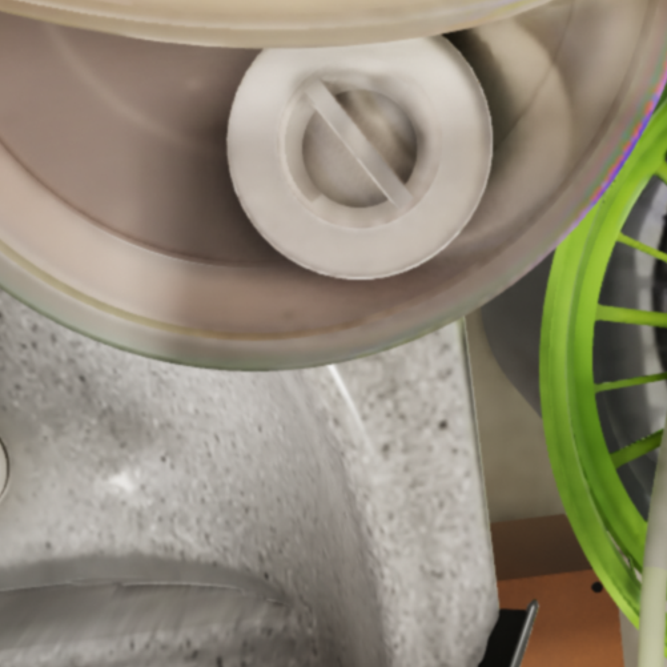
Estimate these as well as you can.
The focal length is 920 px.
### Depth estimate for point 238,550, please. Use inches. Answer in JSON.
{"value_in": 17.6}

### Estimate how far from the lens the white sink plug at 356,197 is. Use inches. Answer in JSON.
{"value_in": 5.2}

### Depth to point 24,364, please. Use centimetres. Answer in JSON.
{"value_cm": 46.9}

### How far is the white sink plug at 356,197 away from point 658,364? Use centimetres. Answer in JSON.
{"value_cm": 66.1}

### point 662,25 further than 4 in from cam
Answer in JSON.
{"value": true}

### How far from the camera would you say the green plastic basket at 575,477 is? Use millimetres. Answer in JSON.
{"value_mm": 501}

